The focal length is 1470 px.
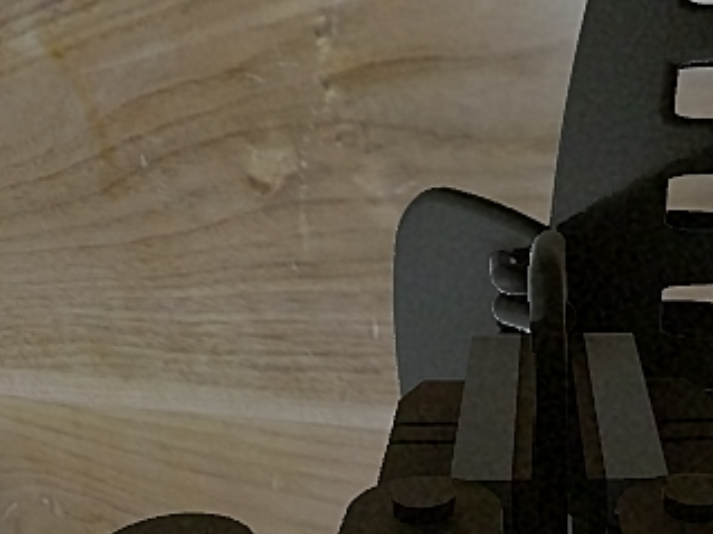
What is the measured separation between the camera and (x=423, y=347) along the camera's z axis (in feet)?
0.612

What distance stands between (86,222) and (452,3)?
19.4cm

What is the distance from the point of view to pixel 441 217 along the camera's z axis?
178mm

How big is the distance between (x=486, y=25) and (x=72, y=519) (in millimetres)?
332

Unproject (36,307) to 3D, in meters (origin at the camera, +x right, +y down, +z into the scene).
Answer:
(-0.106, 0.013, 0.505)

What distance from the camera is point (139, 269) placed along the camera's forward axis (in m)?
0.439

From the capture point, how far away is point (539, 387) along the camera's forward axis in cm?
14.7

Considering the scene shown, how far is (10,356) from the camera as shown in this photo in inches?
21.26

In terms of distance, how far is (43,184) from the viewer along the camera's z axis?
1.520 ft

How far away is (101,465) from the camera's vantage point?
0.519 m

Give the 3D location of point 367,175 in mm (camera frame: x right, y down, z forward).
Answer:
(3, -21, 336)

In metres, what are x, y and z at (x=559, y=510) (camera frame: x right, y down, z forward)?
(0.021, 0.025, 0.150)

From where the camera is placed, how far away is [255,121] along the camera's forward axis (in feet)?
1.185

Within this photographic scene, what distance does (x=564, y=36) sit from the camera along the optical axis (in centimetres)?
27.2
